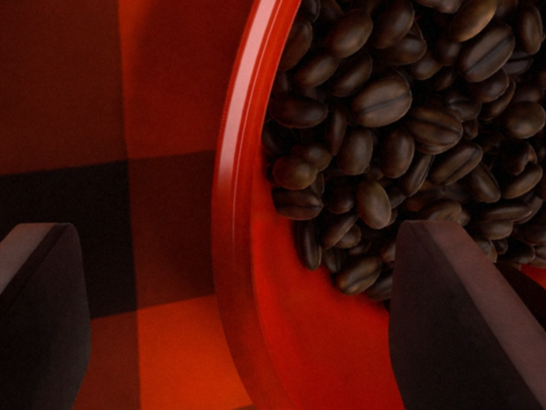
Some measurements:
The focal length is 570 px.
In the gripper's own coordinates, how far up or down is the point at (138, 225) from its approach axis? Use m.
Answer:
down: 0.017 m
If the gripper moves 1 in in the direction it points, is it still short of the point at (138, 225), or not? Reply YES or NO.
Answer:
YES
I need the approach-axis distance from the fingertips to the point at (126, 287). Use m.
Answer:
0.052 m
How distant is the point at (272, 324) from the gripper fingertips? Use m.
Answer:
0.026 m
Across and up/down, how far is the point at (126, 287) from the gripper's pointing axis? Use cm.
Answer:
left: 2.8 cm, down: 3.3 cm
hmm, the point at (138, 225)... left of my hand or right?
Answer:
left
